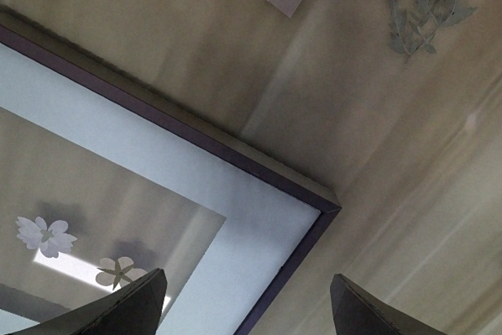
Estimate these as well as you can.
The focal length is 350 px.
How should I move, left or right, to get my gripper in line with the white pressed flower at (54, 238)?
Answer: Left
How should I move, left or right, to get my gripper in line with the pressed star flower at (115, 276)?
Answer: Left
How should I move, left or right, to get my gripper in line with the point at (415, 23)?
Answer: Right
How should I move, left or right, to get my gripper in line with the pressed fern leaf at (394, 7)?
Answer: Right
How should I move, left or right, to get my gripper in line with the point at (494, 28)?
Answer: Right
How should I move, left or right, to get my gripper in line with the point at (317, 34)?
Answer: Right
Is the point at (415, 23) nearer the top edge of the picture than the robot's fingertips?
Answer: Yes
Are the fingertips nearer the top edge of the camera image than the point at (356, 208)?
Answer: No
